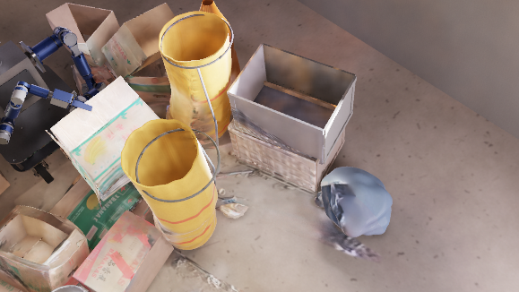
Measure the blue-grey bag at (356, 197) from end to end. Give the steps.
Real span ≈ 37.0 cm
Edge pixels: (356, 167), (356, 237)
Span in the image = 237 - 167 = 70 px
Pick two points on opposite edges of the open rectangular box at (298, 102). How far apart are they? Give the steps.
Real span ≈ 61.6 cm
Edge pixels: (236, 77), (347, 123)
Span in the image = sqrt((347 - 236)^2 + (123 - 77)^2) = 120 px
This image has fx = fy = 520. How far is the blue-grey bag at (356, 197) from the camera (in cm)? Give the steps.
Distance from the camera = focal length * real span / span in the image = 520 * 37.0 / 70 = 274.9 cm
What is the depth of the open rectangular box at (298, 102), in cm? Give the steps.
Distance from the camera = focal length * real span / span in the image = 520 * 61.6 / 120 = 266.9 cm
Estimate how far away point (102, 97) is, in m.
2.46
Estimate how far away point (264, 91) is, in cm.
286.0
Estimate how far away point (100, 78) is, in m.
3.29
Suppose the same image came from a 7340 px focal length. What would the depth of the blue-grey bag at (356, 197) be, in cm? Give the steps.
Distance from the camera = focal length * real span / span in the image = 7340 * 37.0 / 70 = 3879.7 cm
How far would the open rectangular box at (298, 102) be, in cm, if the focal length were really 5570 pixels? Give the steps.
Distance from the camera = focal length * real span / span in the image = 5570 * 61.6 / 120 = 2859.3 cm
